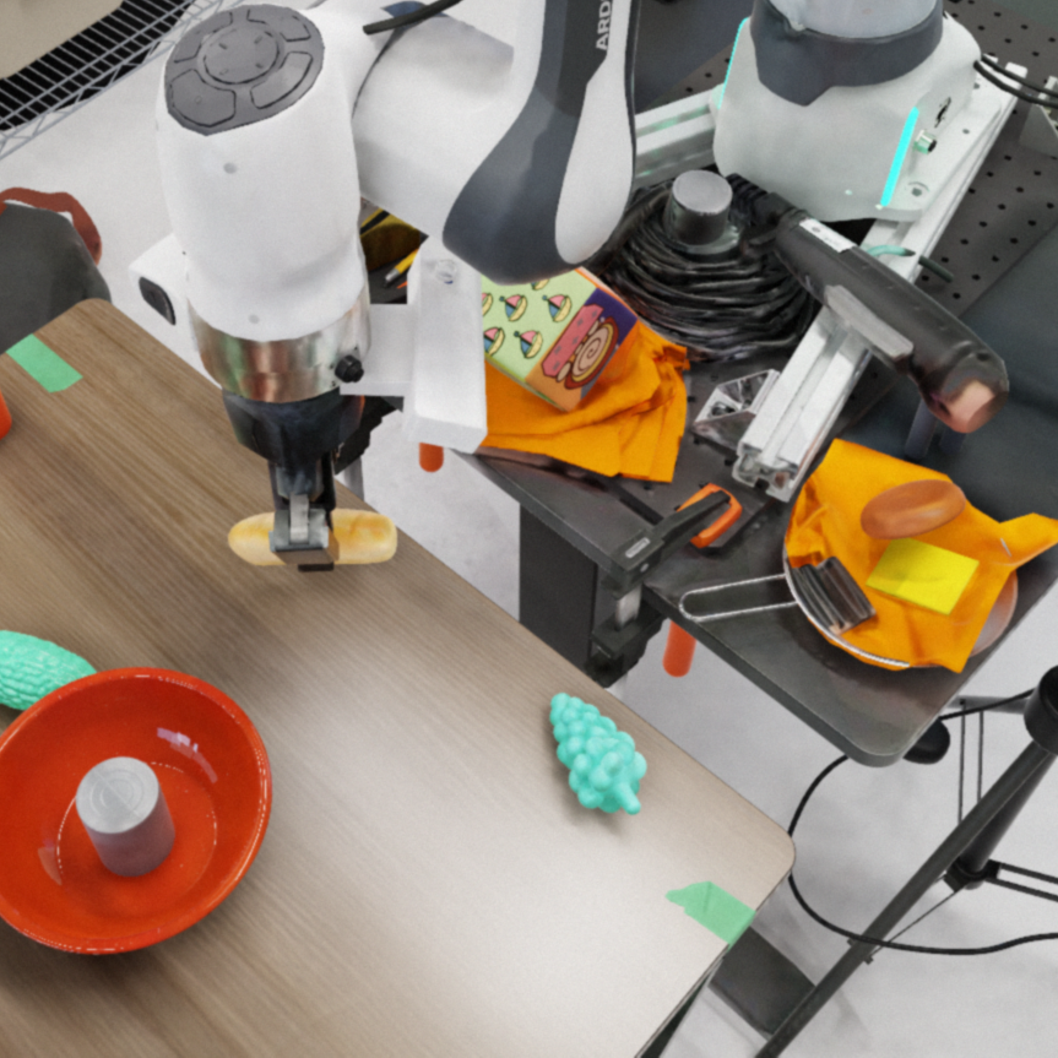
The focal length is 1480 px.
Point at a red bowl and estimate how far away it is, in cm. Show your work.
Location: (114, 913)
Endpoints: (6, 922), (230, 698)
Size in the image = sqrt((230 - 6)^2 + (922 - 698)^2) = 317 px
Actual size: about 15.9 cm
Distance = focal length * actual size / size in the image = 1480 * 15.9 / 317 = 74.2 cm
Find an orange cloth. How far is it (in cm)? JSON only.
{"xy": [810, 542], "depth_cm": 88.9}
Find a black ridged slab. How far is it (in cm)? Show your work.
Location: (826, 593)
Endpoints: (812, 563), (854, 627)
Size in the image = sqrt((854 - 812)^2 + (627 - 563)^2) = 77 px
Actual size: about 4.7 cm
Distance = focal length * actual size / size in the image = 1480 * 4.7 / 77 = 90.3 cm
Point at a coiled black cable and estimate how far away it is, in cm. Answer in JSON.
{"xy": [620, 244], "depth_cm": 101.0}
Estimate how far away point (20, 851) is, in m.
0.799
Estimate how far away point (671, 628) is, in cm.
102.0
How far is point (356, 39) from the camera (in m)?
0.654
